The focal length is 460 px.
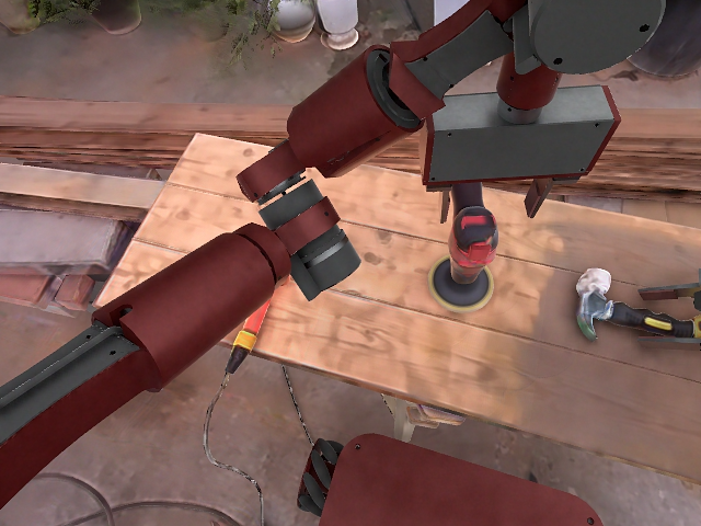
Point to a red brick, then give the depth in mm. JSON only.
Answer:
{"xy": [43, 289], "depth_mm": 1112}

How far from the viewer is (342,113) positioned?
0.346 meters

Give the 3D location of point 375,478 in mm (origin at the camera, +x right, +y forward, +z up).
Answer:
(51, 953, -445)

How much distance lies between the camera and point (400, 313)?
2.256 ft

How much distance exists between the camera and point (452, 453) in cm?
127.3

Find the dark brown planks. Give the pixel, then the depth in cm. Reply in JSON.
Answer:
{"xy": [37, 203], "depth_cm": 106.8}

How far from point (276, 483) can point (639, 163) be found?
116.9 cm

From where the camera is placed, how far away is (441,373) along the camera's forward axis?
643 mm

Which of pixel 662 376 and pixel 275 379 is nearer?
pixel 662 376

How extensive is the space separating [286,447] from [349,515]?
0.426 meters

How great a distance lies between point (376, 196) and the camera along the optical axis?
2.591ft

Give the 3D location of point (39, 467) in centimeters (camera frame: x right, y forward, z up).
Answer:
(-18.7, 27.8, -12.3)

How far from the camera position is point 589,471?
1.227 m

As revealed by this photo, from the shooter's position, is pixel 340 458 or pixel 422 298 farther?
pixel 340 458

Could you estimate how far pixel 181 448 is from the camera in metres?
1.329

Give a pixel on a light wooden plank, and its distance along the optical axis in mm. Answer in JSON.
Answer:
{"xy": [83, 191], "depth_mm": 1060}

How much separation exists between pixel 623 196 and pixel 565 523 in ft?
2.195

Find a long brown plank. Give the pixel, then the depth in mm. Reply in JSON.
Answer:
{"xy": [123, 111], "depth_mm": 1001}

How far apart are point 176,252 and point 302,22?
1618 millimetres

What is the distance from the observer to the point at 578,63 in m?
0.247

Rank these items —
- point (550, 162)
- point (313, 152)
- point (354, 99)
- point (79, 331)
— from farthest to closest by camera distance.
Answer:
point (79, 331), point (550, 162), point (313, 152), point (354, 99)
